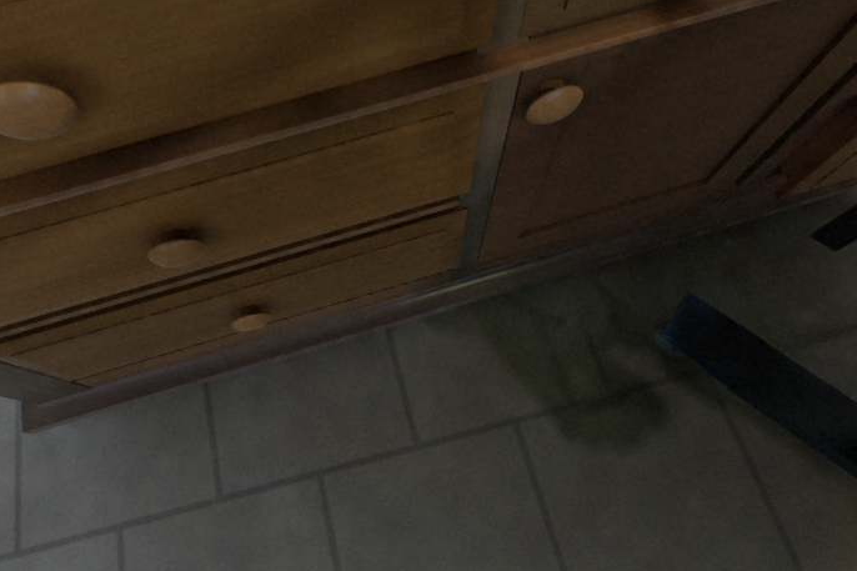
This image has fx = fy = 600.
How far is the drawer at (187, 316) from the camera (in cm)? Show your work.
Physical size ≈ 51.9 cm
Edges: (15, 366), (463, 236)
Size in the image = √((463 - 15)² + (366 - 236)²) = 466 px
Distance from the camera = focal length × physical size / size in the image = 600 × 51.9 / 466 = 66.8 cm
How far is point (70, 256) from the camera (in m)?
0.483
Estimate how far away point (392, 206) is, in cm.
56.7
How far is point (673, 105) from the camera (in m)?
0.579
